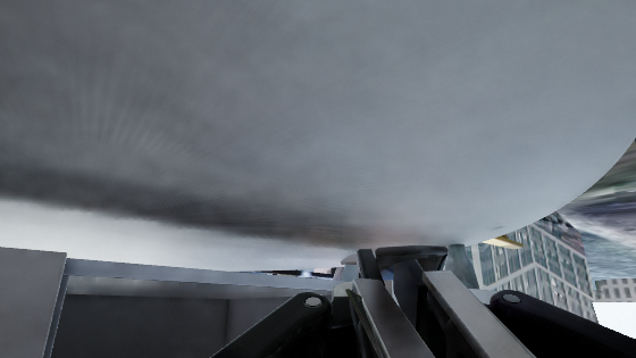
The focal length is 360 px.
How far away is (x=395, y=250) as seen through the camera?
10.4cm

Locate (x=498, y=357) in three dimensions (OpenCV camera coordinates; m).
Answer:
(0.039, 0.038, 0.077)

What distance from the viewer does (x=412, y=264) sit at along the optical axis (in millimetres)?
145

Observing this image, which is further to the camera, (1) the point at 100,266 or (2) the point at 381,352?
(1) the point at 100,266

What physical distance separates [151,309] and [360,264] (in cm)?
42.2

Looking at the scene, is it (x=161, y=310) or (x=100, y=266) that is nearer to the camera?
(x=100, y=266)

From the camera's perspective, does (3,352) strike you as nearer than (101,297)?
Yes

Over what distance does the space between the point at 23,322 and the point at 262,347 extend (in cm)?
14.6

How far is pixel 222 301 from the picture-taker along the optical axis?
1.754 feet

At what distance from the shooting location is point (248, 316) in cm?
49.3

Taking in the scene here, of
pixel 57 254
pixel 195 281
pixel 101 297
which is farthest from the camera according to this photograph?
pixel 101 297

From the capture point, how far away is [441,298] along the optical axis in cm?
10.3

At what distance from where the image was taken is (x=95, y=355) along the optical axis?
0.423 meters

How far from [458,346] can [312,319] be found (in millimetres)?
40

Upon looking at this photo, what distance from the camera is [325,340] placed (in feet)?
0.359

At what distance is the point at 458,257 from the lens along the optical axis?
19.48 inches

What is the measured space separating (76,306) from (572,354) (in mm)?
489

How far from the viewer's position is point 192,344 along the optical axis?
493 millimetres

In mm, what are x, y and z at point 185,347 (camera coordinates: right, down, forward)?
(-178, 226, 487)

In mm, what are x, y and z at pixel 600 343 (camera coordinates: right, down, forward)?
(72, 42, 93)

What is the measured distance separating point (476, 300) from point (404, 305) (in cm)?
4.9

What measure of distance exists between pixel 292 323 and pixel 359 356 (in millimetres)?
21

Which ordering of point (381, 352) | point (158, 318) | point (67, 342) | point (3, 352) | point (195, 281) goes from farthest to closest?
point (158, 318), point (67, 342), point (195, 281), point (3, 352), point (381, 352)
